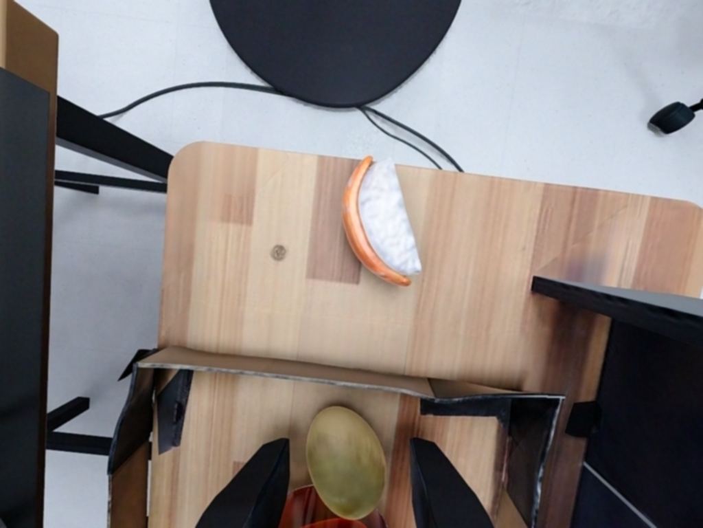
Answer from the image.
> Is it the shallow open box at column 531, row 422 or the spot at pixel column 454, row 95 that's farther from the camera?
The spot at pixel column 454, row 95.
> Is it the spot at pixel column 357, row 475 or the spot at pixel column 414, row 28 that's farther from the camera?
The spot at pixel column 414, row 28.
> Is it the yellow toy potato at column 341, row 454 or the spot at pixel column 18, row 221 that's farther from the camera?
The spot at pixel column 18, row 221.
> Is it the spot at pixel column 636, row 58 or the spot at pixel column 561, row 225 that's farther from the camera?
The spot at pixel column 636, row 58.
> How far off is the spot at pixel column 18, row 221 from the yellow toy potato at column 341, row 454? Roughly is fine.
Approximately 20 cm.
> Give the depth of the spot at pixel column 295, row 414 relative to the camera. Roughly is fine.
Approximately 13 cm.
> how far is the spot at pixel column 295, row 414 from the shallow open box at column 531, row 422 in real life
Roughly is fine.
Approximately 12 cm.
